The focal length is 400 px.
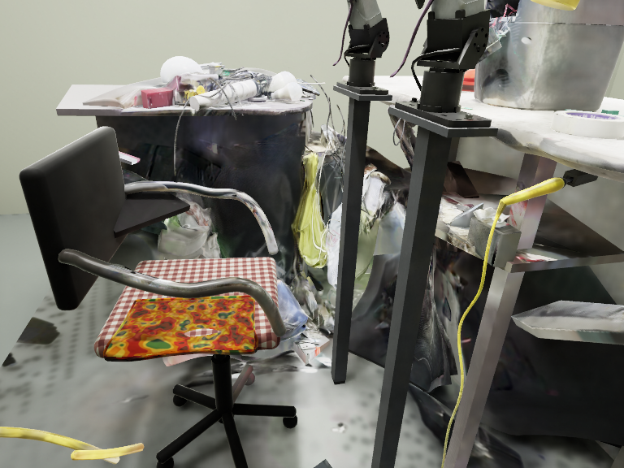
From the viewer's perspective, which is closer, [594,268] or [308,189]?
[594,268]

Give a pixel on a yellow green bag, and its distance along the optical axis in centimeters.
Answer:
[309,224], 150.2 centimeters

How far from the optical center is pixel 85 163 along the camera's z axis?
2.679 ft

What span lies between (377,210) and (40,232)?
1.080 m

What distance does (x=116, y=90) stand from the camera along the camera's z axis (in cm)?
112.9

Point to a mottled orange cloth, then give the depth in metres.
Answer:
(150, 328), 0.829 metres

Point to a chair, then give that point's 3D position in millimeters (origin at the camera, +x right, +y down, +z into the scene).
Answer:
[66,223], at (-445, -20, 732)

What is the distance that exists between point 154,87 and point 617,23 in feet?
3.656

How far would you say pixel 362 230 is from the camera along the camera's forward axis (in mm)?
1475

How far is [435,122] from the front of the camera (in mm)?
608

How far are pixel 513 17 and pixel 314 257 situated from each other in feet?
3.181

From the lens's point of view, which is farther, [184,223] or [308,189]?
[308,189]

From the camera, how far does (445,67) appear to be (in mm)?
611

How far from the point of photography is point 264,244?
1.590 meters

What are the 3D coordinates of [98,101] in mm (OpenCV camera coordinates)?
(-575, -356, 1090)

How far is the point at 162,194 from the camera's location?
111.3cm

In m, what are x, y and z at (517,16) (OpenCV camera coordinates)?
(0.410, -0.433, 0.804)

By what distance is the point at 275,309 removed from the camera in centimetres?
80.2

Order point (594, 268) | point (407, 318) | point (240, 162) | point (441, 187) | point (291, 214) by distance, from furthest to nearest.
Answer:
point (291, 214), point (240, 162), point (594, 268), point (407, 318), point (441, 187)

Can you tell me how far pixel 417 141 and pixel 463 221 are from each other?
0.266 m
